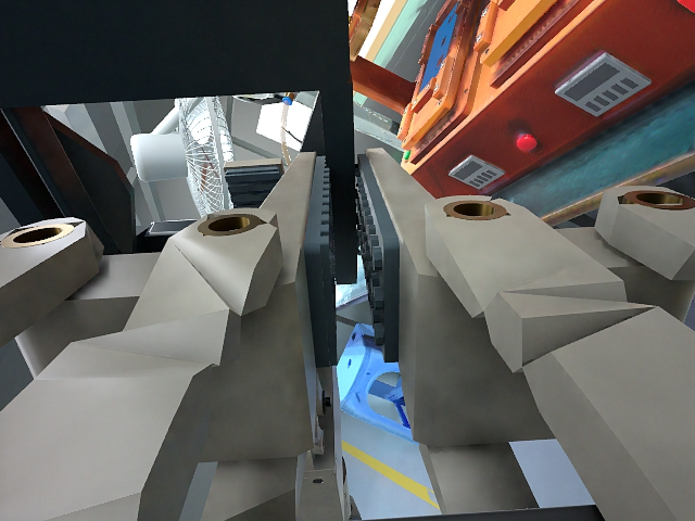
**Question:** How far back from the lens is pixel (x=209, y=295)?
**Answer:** ~2.8 cm.

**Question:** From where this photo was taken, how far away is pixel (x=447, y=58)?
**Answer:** ~48.8 cm.

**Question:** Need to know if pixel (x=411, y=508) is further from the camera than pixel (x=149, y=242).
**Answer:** Yes.

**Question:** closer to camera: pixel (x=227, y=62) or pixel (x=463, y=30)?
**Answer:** Pixel (x=227, y=62).

